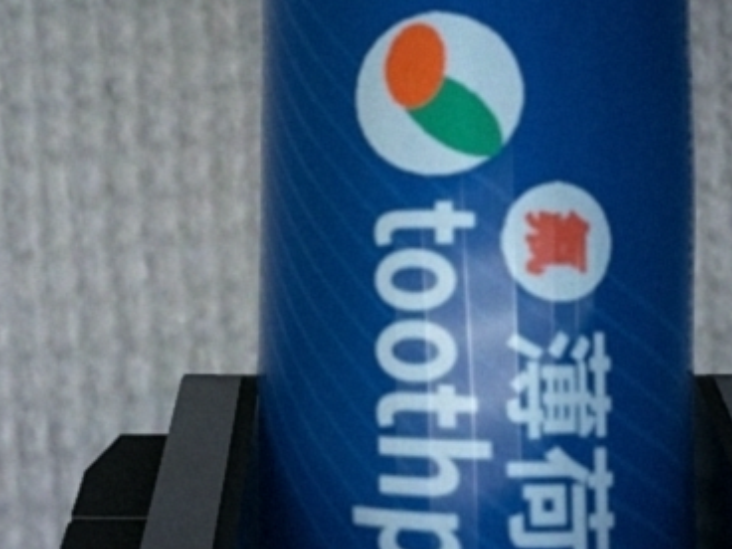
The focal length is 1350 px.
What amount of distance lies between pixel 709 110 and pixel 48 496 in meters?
0.174

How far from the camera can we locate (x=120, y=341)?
1.015ft

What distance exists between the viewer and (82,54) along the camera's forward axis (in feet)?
1.022

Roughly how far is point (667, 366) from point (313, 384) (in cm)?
2.7

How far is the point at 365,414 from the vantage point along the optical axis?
10.0 cm

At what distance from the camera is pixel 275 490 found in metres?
0.107

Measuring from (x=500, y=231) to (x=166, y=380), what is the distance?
22.0 centimetres

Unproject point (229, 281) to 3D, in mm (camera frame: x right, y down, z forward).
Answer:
(-31, 2, 309)

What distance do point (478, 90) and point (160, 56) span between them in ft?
0.735

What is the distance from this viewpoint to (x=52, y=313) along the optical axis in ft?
1.017

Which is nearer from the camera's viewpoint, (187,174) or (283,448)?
(283,448)

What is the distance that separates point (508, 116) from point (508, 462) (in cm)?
2.5

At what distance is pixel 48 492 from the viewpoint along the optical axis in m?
0.309

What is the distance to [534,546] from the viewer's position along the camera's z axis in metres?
0.097

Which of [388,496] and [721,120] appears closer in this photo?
[388,496]

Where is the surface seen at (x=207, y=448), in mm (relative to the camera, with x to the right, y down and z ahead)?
(-12, 13, 105)

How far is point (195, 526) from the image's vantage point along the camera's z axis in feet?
0.320

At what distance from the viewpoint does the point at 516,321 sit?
0.097 m

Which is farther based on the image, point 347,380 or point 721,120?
point 721,120

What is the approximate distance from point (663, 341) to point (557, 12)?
26 mm

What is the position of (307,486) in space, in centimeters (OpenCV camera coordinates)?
(-0.4, 1.6, 10.3)
